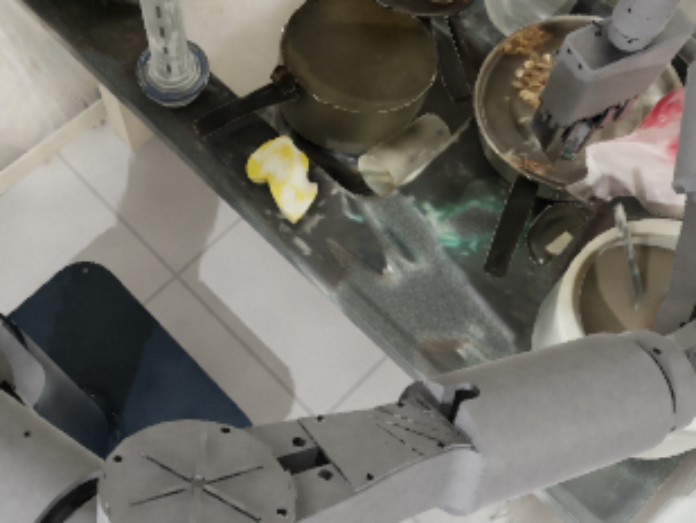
Which lies at the greater depth: the surface at (x=233, y=125) or the surface at (x=510, y=420)?
=> Probably the surface at (x=233, y=125).
Which of the surface at (x=593, y=388) and the surface at (x=688, y=465) is the camera farther from?
=> The surface at (x=688, y=465) is deeper.
What distance is the surface at (x=136, y=420) from the camera at? (in inches)
=> Roughly 57.5 inches.
Please estimate how far the surface at (x=688, y=465) lies from the surface at (x=510, y=420). (in inches)
=> Estimated: 27.2 inches.
What's the z-distance of the surface at (x=559, y=206) from the camera? (in inches)
=> It's roughly 34.1 inches from the lens.
Depth of the surface at (x=95, y=494) from the viewer? (in inches)
=> 14.4 inches.
How far are the surface at (x=593, y=388) and the surface at (x=233, y=125) from each other? (in inches)
=> About 28.0 inches.
